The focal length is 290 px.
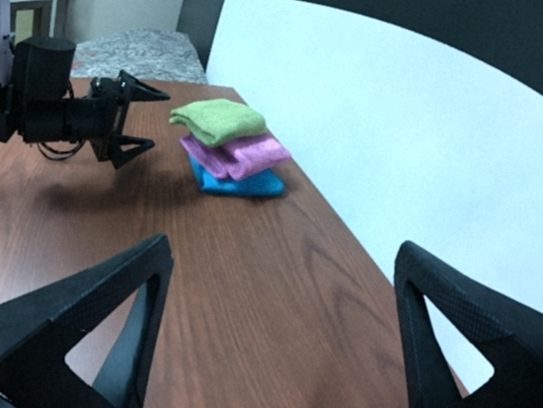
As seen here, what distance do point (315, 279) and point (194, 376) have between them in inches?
8.19

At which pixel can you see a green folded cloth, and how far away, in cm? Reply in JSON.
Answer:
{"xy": [208, 123], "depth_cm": 42.4}

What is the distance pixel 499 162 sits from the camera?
260mm

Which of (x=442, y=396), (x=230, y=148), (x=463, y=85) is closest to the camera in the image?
(x=442, y=396)

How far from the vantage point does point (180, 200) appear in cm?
42.2

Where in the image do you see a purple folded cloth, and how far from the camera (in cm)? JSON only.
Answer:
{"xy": [220, 173], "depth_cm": 44.8}

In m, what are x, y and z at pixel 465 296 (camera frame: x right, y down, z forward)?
(0.045, 0.022, 0.054)

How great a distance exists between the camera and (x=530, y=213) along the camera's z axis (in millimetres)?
227

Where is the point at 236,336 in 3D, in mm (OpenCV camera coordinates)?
(-38, 142, 283)

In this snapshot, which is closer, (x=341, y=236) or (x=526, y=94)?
(x=526, y=94)

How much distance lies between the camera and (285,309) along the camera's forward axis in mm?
328

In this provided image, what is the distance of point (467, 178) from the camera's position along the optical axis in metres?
0.300

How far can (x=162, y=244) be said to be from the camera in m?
0.094

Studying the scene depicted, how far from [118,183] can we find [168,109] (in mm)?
325

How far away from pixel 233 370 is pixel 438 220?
314mm

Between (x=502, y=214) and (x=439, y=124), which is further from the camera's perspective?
(x=439, y=124)

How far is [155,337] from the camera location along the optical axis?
0.285 feet

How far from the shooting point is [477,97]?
0.896 feet

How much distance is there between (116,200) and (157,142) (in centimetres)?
18.8
